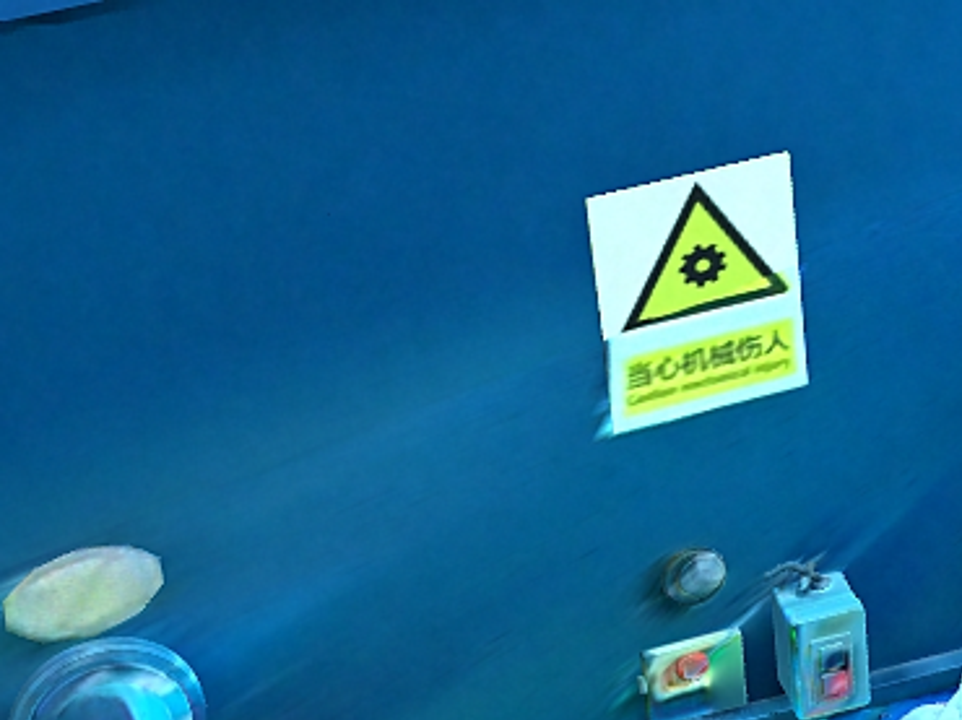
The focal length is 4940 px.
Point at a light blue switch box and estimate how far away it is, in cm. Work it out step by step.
Location: (815, 622)
Edges: (810, 561), (830, 714)
Span in pixels = sqrt((830 - 810)**2 + (714 - 561)**2) = 154 px
Actual span ~ 12.1 cm
Depth = focal length * actual span / span in pixels = 4940 * 12.1 / 154 = 388.1 cm
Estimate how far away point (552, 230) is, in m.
3.54
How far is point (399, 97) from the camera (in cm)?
342.9
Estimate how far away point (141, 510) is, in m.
3.56
